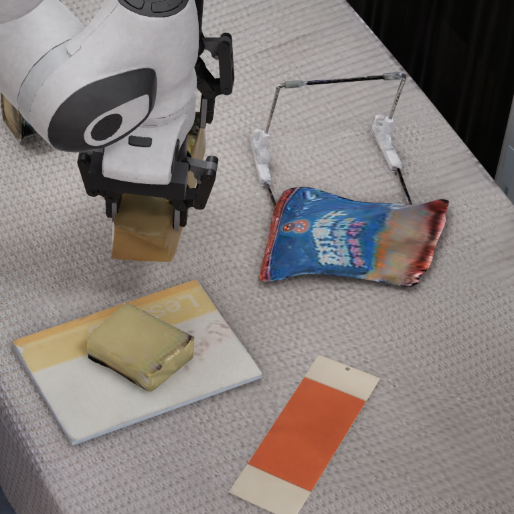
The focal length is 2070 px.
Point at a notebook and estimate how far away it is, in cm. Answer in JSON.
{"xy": [59, 360], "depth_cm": 208.0}
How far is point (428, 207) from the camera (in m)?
2.257
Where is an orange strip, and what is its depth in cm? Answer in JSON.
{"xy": [282, 478], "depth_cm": 199.8}
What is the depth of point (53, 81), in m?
1.793
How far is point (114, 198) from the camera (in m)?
2.050
